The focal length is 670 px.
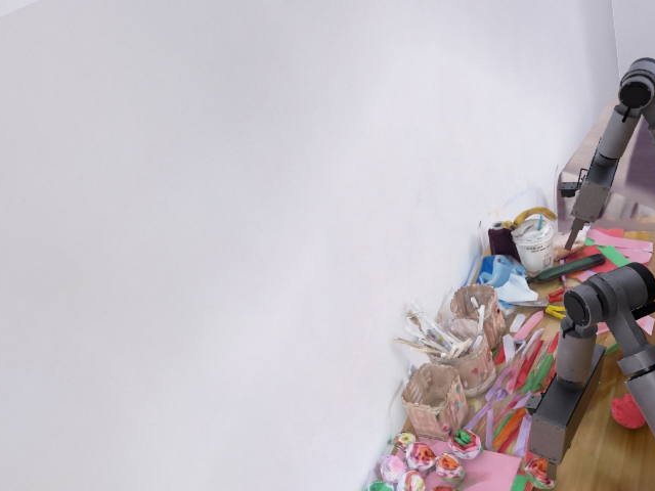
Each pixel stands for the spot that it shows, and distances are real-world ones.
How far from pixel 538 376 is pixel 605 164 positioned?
1.321 feet

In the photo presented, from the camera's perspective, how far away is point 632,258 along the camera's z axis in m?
1.447

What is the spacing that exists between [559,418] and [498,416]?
35.5 centimetres

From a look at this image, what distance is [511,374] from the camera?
1.274 m

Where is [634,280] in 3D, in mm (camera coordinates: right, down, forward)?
(366, 42, 808)

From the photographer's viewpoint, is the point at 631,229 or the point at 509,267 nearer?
the point at 509,267

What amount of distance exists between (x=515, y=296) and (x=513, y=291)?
0.013 meters

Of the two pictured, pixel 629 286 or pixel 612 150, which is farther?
pixel 612 150

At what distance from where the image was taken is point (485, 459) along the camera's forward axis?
1.119 meters

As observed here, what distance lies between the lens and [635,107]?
3.627ft

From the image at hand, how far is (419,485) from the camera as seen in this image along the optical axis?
1077mm

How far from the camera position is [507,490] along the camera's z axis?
3.473ft

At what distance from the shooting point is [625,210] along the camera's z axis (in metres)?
1.948

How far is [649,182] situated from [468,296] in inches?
37.05

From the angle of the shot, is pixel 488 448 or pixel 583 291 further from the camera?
pixel 488 448

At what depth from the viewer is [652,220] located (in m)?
1.895

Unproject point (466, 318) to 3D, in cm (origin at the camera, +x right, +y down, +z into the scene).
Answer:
(27.3, 14.4, 131.9)
